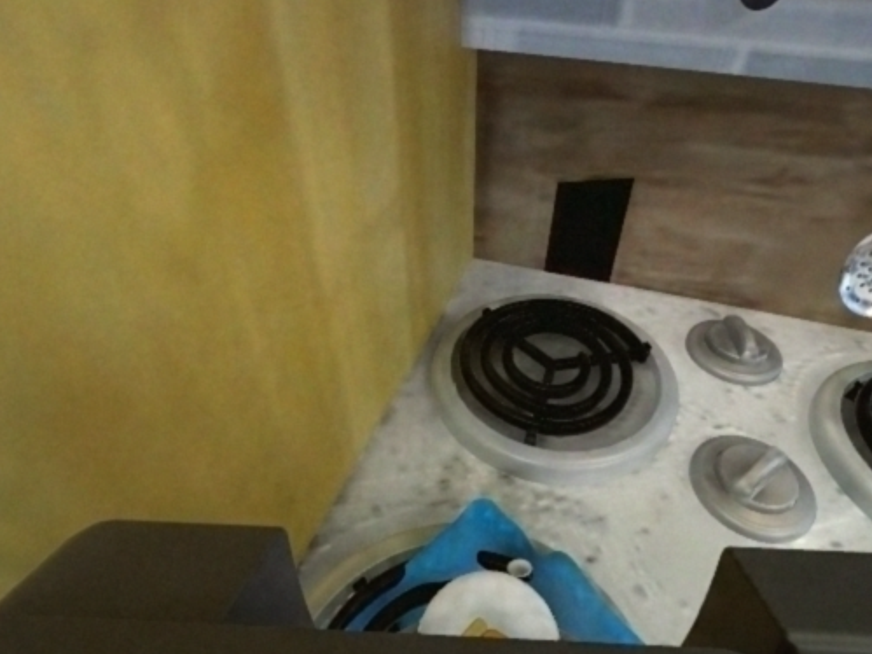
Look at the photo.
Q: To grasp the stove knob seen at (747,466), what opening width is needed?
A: The stove knob seen at (747,466): about 3.5 centimetres.
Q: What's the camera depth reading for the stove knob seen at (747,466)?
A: 23.7 centimetres, roughly.
